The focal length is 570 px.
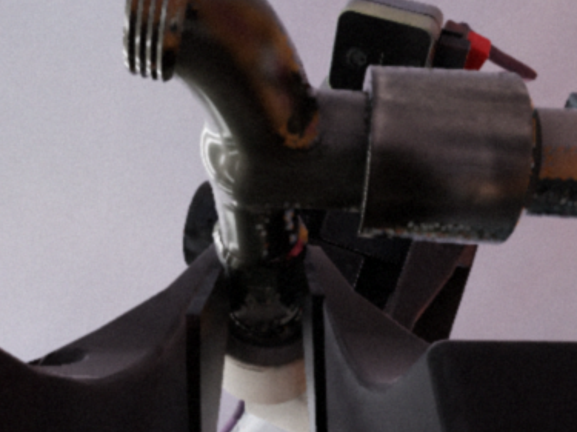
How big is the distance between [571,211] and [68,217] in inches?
32.02

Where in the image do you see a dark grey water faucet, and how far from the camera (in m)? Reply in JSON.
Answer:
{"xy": [491, 148], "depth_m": 0.084}

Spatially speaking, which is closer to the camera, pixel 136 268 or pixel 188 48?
pixel 188 48

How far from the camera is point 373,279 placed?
25.1 cm

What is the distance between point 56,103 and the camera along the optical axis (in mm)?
792

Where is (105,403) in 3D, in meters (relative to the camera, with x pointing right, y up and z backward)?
(-0.018, -0.018, -0.056)

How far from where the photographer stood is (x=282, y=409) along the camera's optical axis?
167 mm

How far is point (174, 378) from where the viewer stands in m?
0.089

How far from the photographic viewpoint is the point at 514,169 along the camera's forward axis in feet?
0.275

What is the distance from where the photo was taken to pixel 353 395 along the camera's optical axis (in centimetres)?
7.0

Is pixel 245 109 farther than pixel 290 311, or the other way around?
pixel 290 311

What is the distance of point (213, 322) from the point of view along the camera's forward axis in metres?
0.112

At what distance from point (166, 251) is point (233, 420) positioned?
1.372 ft

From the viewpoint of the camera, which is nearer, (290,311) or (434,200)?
(434,200)

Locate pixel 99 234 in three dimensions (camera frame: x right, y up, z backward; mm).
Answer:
(-272, -26, -815)

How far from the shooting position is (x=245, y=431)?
386 mm

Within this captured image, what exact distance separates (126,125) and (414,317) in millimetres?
669

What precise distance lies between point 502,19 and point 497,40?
2.4cm
